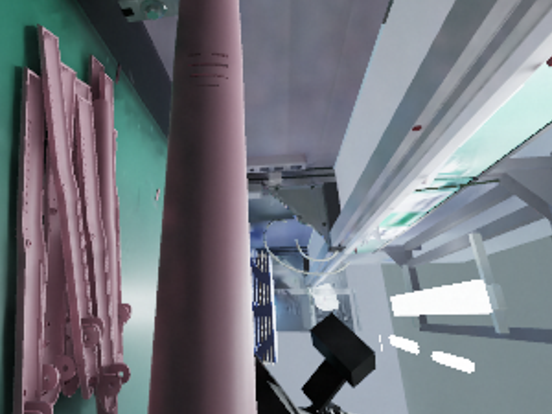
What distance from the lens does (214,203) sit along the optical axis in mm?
116

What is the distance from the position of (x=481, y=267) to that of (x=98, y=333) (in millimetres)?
1669

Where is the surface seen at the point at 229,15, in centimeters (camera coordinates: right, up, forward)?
(-2.2, 8.4, 15.6)

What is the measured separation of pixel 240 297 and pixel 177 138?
5.5cm

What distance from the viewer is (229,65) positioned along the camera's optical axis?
0.142 metres

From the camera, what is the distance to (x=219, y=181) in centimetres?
11.9

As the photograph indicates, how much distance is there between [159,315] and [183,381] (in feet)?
0.056

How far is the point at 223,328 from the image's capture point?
0.102 meters

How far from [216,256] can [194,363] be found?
26 millimetres

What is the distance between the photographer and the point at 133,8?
0.376 metres

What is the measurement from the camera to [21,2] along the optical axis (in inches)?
9.64

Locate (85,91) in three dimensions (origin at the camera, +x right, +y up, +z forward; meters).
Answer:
(-0.190, 0.113, 0.337)

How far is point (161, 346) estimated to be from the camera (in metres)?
0.100

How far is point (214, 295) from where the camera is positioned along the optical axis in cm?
10.4

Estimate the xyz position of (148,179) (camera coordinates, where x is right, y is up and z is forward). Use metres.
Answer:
(-0.199, 0.044, 0.554)

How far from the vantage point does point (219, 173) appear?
120 millimetres
